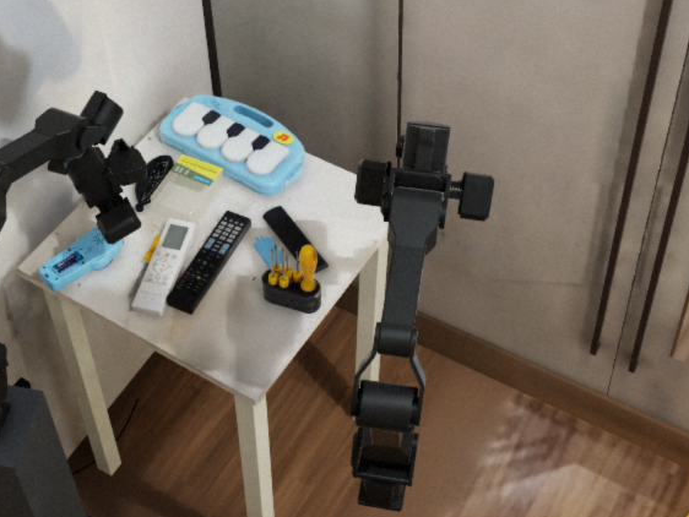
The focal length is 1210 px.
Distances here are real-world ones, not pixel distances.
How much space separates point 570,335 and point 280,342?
0.796 meters

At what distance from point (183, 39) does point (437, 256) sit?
2.246ft

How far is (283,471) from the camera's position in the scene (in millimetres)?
2592

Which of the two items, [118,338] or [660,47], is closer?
[660,47]

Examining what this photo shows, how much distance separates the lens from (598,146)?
81.32 inches

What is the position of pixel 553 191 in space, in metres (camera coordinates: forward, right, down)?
(2.205, 0.371, -0.118)

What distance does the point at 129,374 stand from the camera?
271.0 centimetres

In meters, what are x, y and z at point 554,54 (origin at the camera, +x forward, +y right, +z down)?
(1.965, 0.331, -0.322)

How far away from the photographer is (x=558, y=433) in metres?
2.656

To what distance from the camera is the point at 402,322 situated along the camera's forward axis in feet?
4.672

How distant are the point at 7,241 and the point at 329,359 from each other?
931mm

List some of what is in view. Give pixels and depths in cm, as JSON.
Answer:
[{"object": "black tv remote", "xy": [205, 267], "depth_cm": 200.0}, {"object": "clear plastic case", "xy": [183, 179], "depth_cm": 209.6}, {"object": "white air conditioner remote", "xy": [151, 298], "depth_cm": 196.0}, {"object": "black screwdriver holder", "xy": [293, 289], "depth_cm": 194.3}, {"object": "blue toy piano", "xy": [260, 167], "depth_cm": 211.2}]

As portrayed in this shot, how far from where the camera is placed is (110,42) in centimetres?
209.8

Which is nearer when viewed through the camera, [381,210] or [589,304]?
[381,210]

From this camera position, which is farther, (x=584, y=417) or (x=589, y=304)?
(x=584, y=417)

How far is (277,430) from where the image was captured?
2653mm

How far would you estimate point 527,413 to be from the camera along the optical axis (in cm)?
268.6

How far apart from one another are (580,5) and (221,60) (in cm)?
80.7
